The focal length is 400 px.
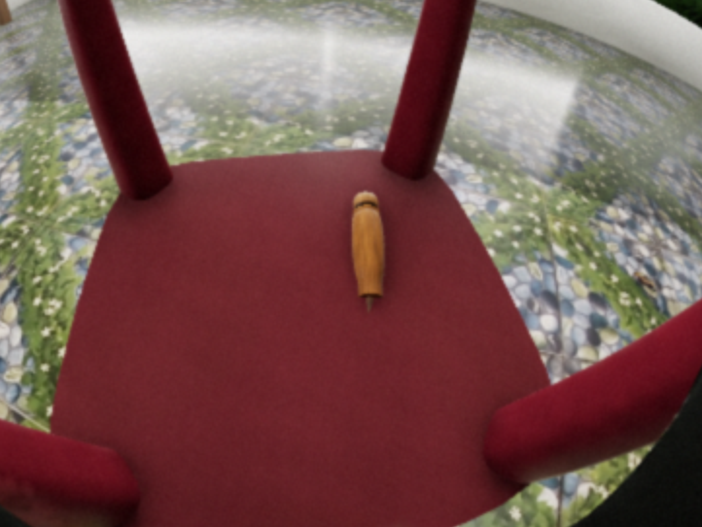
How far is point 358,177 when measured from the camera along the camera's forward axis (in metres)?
0.314

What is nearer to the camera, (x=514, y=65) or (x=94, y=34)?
(x=94, y=34)

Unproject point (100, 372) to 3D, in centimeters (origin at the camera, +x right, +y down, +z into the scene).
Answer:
(-14.1, 6.4, 19.0)

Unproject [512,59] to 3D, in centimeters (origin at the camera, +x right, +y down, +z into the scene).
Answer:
(75.2, -90.7, 155.3)

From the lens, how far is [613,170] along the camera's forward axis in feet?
3.632

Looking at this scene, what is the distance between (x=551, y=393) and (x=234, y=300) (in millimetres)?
179

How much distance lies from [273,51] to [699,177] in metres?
1.819

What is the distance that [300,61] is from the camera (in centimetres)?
129.4

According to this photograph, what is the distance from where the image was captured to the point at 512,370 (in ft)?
0.725

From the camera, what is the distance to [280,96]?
1129 millimetres

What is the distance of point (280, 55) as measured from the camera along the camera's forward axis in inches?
51.88

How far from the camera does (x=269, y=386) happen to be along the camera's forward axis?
0.658 ft

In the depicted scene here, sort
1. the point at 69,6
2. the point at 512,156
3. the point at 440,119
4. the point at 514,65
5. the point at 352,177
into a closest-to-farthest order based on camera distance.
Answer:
the point at 69,6 < the point at 440,119 < the point at 352,177 < the point at 512,156 < the point at 514,65

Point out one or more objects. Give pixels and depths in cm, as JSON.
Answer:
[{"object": "chisel", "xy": [364, 257], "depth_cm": 25.1}, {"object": "red seat", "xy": [393, 409], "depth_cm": 20.0}]

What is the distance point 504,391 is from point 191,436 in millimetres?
172

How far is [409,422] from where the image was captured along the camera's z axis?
0.644ft

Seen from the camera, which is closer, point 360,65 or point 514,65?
point 360,65

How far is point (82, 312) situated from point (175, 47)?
5.063 ft
